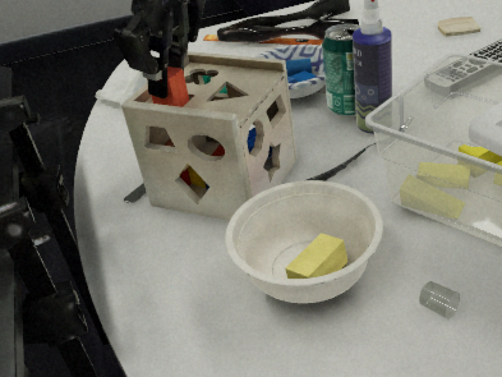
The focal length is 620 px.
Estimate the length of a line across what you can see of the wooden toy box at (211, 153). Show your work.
Actual span ≈ 20.9 cm
Edges: (199, 52), (219, 218)
Apparent span = √((219 - 199)² + (218 - 52)²) = 167 px
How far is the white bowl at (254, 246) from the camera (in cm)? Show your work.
Actual span ≈ 14.4 cm
Edges: (256, 286), (353, 189)
Apparent span = √((353 - 256)² + (286 - 189)²) = 137 px
Distance from the camera = focal length · actual span / apparent span = 620 · 14.4 / 137 = 65.2 cm
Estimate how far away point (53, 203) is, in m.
0.666
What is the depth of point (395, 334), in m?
0.566
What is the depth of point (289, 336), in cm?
57.4
